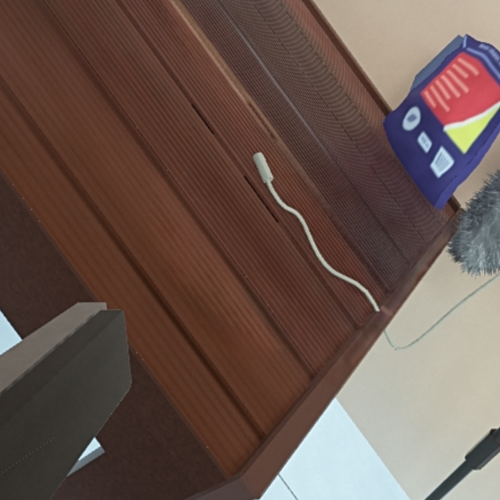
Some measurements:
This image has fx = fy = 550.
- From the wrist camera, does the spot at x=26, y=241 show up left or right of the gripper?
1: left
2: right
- 1
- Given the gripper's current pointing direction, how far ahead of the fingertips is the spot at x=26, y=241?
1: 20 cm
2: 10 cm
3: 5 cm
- 1
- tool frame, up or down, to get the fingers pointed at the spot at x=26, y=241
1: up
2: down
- 2
